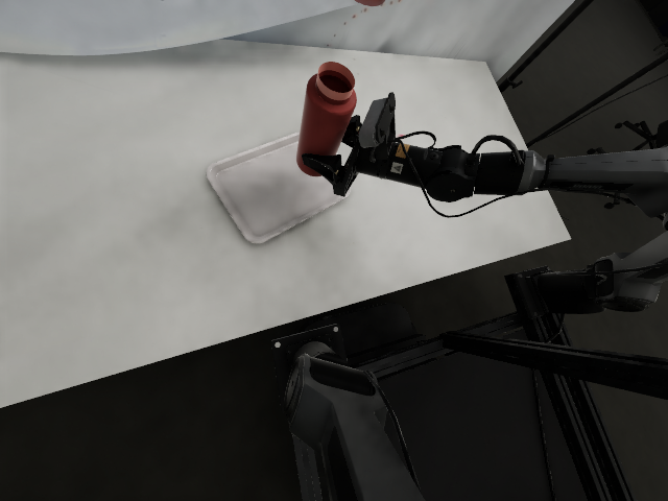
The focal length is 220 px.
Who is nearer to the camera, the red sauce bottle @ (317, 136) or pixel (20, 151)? The red sauce bottle @ (317, 136)
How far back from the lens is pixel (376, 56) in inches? Approx. 26.0 in
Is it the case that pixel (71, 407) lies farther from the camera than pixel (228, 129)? Yes
